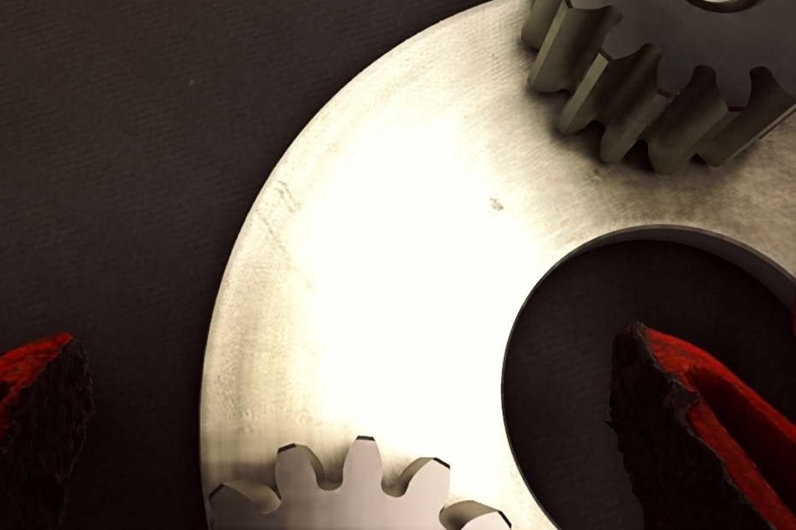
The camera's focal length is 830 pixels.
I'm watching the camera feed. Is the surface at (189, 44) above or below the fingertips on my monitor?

above

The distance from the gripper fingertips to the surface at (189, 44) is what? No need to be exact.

8 centimeters

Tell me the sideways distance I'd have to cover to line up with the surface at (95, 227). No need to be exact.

left: 4 centimeters

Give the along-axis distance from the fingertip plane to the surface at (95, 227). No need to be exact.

4 centimeters

